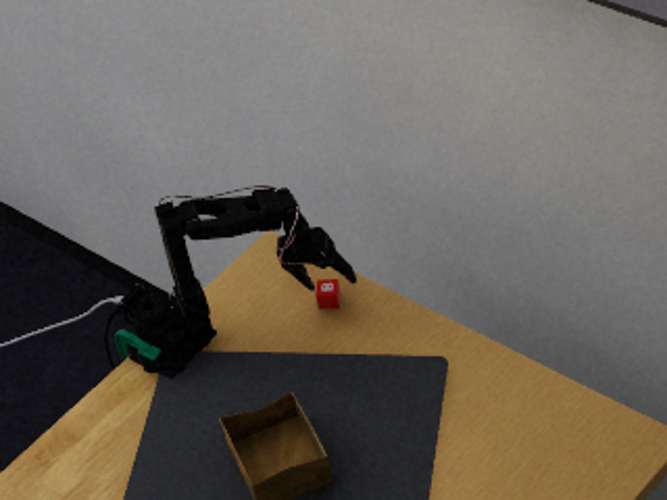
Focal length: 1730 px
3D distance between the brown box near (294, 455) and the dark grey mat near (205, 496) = 0.4 ft
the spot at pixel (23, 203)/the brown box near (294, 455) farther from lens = the spot at pixel (23, 203)
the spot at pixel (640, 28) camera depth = 6.8 ft
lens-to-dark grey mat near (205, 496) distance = 7.2 ft
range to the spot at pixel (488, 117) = 7.8 ft
